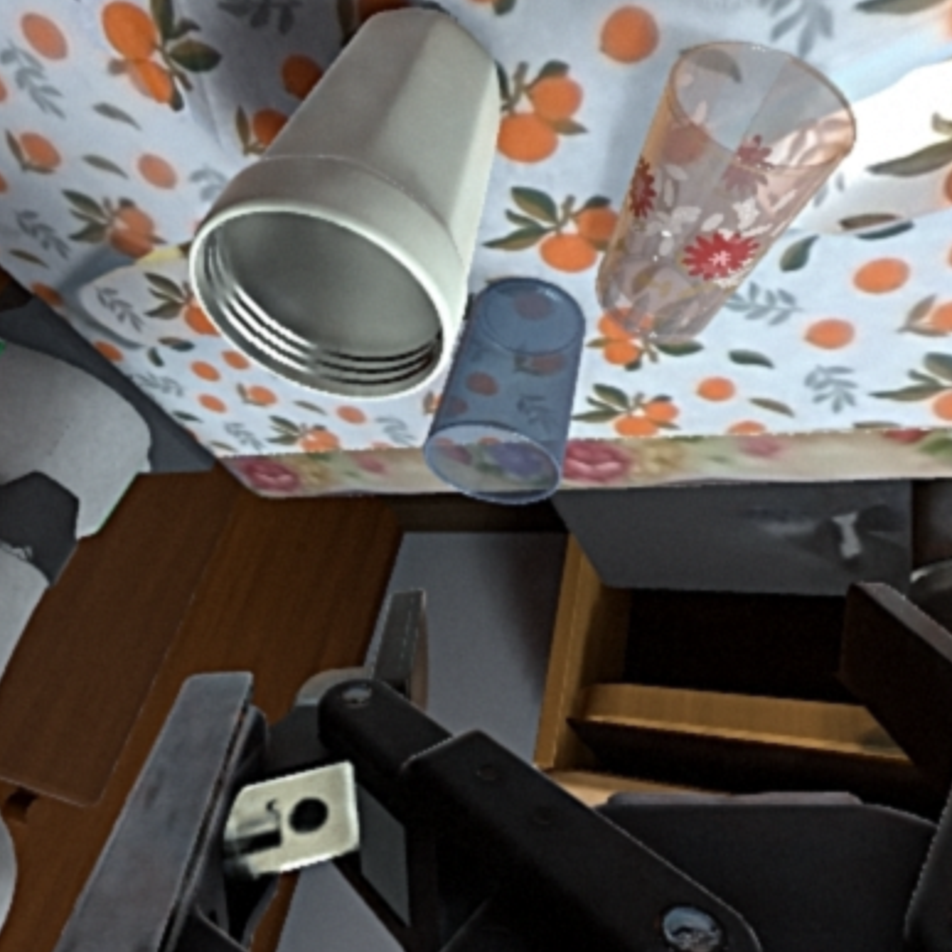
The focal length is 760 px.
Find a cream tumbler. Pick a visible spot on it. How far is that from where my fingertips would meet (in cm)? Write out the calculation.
Where the fingertips would meet: pixel (620, 603), depth: about 16.7 cm
Cream tumbler: pixel (293, 244), depth: about 29.2 cm
Ahead = object depth - fingertip depth = 29.2 - 16.7 = 12.5 cm
Right of the fingertips: about -9.5 cm
Down from the fingertips: about -10.9 cm
Distance = sqrt(ahead^2 + right^2 + down^2) = sqrt(12.5^2 + (-9.5)^2 + (-10.9)^2) = 19.1 cm
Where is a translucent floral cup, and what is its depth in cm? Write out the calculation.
Location: (763, 134)
Edge pixels: (647, 139), (772, 244)
Span in the image = sqrt((772 - 647)^2 + (244 - 139)^2) = 163 px
Physical span: about 5.9 cm
Depth = focal length * physical span / span in the image = 760 * 5.9 / 163 = 27.5 cm
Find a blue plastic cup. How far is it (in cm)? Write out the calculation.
Location: (490, 444)
Edge pixels: (486, 499), (523, 278)
Span in the image = sqrt((523 - 486)^2 + (499 - 278)^2) = 224 px
Physical span: about 11.4 cm
Depth = focal length * physical span / span in the image = 760 * 11.4 / 224 = 38.7 cm
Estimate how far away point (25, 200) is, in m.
0.440
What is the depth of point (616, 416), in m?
0.468
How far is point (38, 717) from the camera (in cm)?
101.1
